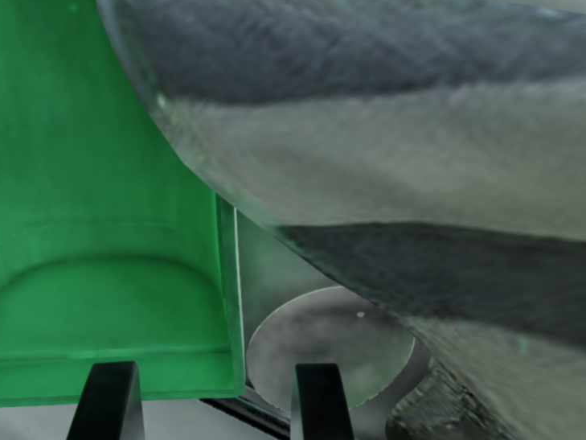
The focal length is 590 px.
What depth would a depth sensor at the camera report for the point at <401, 310>, in cm? A rough figure will do.
10
What depth would a depth sensor at the camera report for the point at <400, 298>, in cm? A rough figure will do.
10
What depth would a depth sensor at the camera report for the point at <320, 184>, in cm? A rough figure will do.
9
What depth would a depth sensor at the camera report for the point at <75, 26>, in cm? A rough figure will do.
13
What depth would a depth sensor at the camera report for the point at <330, 369>, in cm? A rough figure will do.
9
What depth would a depth sensor at the camera report for the point at <501, 40>, in cm? A rough figure will do.
6
Not the pixel distance, the real one: how far is the point at <320, 184> from the point at <75, 26>, in cm? A rough figure will do.
8
The point at <521, 215> — depth, in cm? A rough figure will do.
8
